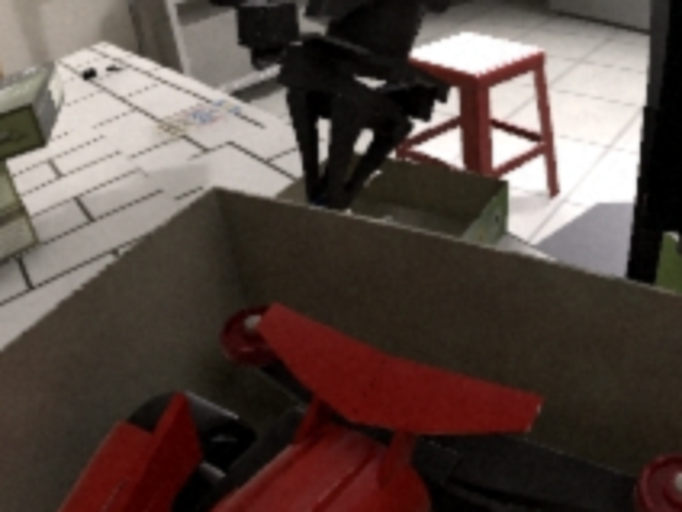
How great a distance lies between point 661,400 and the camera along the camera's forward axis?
0.294ft

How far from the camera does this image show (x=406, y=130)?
1.422 feet

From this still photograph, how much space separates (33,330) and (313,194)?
34.5 centimetres

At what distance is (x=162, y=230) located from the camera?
11.5 cm

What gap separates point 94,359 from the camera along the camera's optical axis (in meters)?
0.11

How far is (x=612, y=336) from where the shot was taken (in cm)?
8.9

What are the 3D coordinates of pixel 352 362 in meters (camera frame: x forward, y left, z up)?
(0.081, -0.001, -0.013)

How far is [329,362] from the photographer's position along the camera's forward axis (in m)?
0.08

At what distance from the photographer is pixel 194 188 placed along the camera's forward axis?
0.59 meters

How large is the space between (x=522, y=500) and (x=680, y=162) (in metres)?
0.08

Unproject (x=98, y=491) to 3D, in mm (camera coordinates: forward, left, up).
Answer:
(82, 33, -31)

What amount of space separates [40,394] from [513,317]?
7.5 cm

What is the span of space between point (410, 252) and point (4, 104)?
1.650 feet

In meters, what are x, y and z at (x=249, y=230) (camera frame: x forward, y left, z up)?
(0.124, 0.017, 0.005)

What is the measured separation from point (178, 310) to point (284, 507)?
0.199 ft

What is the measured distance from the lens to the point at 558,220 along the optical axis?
1.71m

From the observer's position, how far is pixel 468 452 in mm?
94
